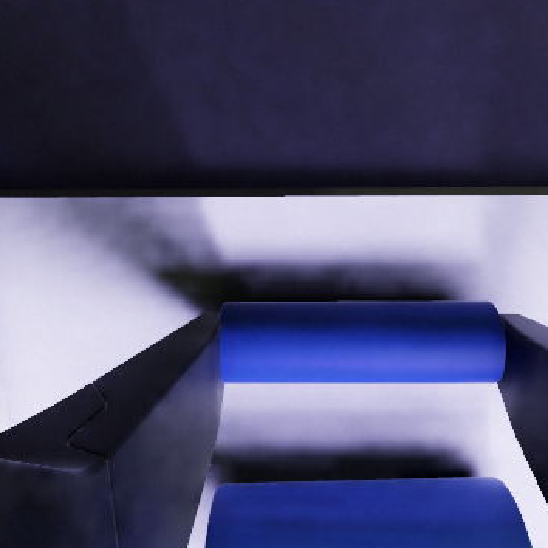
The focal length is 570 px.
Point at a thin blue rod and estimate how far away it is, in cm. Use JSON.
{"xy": [366, 358], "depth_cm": 9.7}
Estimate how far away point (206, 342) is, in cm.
8.8
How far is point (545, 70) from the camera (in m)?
0.105
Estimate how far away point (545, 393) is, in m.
0.084
